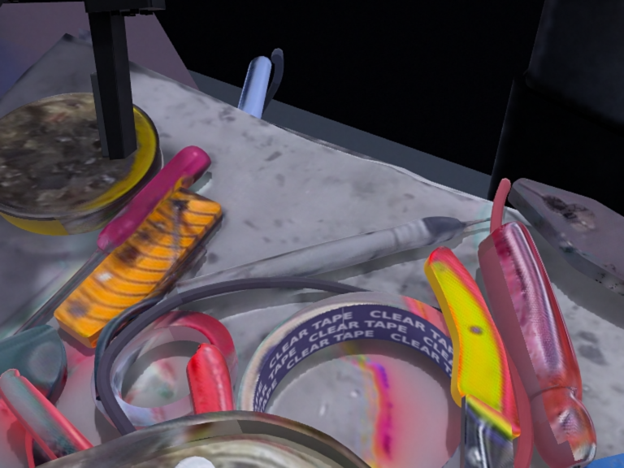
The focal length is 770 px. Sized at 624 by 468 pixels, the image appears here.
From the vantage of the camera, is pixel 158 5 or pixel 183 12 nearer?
pixel 158 5

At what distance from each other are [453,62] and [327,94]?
335 mm

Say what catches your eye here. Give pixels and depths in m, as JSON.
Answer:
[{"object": "clear tape roll", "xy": [309, 337], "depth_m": 0.336}, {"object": "red screwdriver", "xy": [530, 324], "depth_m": 0.317}, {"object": "pink screwdriver", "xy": [127, 219], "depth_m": 0.378}, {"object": "long grey rod", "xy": [316, 256], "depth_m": 0.362}]

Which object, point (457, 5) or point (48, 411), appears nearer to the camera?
point (48, 411)

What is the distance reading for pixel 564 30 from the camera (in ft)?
2.135

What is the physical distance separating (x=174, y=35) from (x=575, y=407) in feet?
6.183

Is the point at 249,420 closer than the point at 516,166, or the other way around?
the point at 249,420

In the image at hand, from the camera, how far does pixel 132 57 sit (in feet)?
4.557

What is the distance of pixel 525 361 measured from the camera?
0.314 metres

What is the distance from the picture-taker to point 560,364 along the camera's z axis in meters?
0.305

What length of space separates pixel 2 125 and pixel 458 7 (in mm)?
1814

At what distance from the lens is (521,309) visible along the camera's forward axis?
0.322 metres

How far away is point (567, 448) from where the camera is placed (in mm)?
291

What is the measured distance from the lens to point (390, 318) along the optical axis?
33.6cm

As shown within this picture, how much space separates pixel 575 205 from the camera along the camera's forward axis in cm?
35.9

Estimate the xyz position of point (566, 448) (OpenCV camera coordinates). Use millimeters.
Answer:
(97, 81, 291)

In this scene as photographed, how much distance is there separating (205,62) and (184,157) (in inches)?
63.62

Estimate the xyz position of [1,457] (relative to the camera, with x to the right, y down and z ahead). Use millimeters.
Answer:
(-126, 90, 311)
